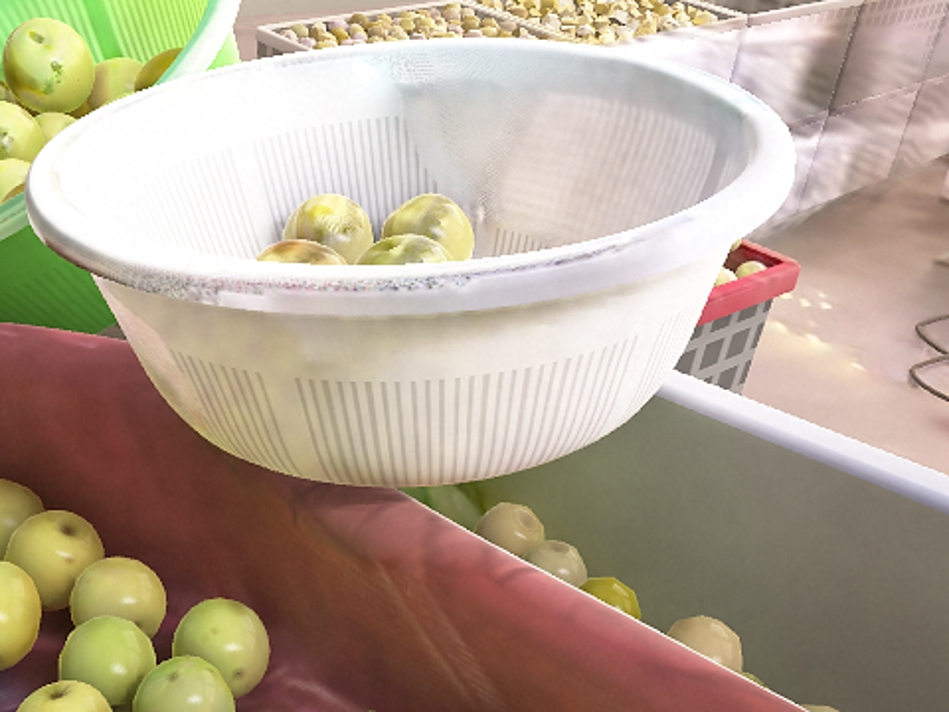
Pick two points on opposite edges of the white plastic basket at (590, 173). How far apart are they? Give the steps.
Actual span ≈ 16.9 cm
Opposite edges: (93, 278), (729, 248)
Span in pixels = √((729 − 93)² + (278 − 248)²) = 637 px
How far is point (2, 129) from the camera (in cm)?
57.1
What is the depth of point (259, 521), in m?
0.397
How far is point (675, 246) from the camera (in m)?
0.293
